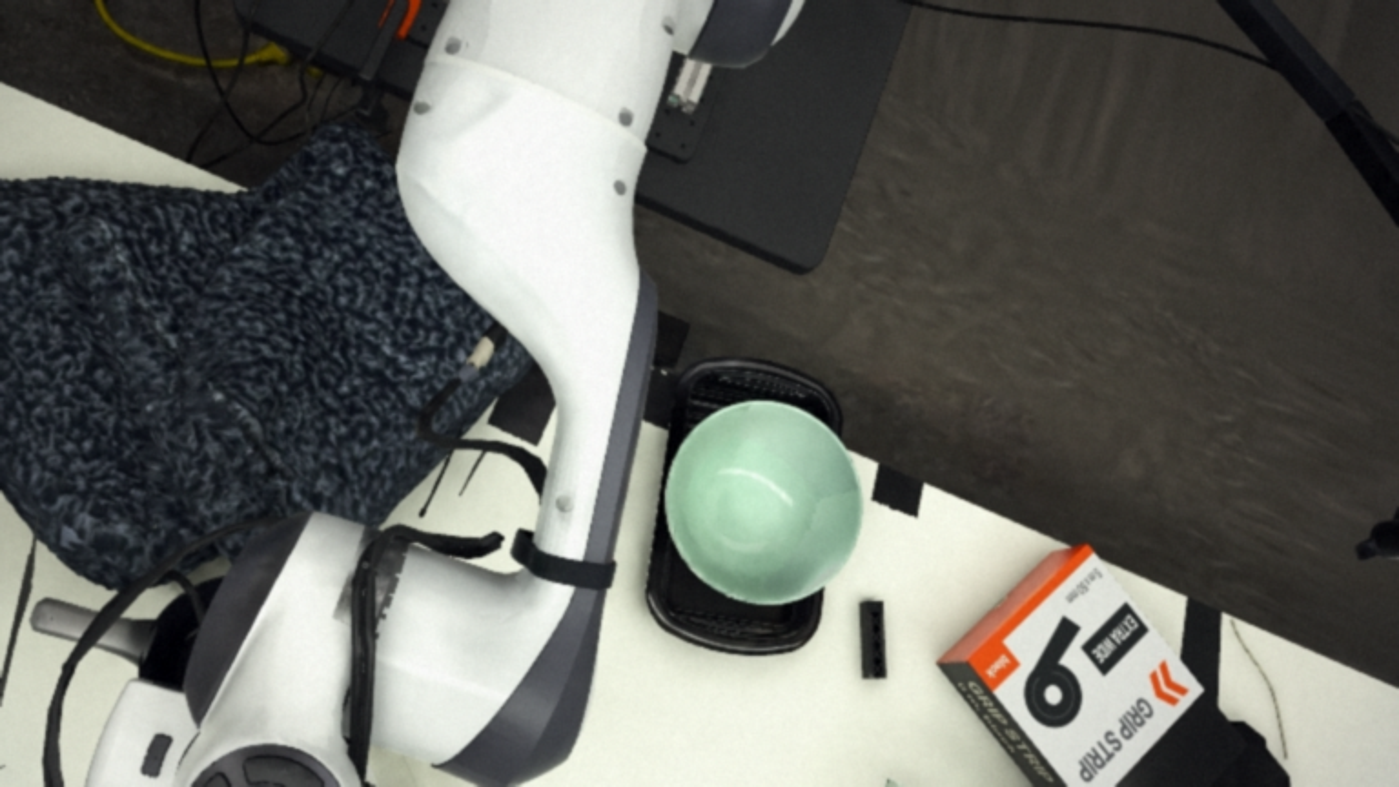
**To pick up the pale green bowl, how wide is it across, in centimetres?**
16.7 centimeters

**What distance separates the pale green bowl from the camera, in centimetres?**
119.2 centimeters

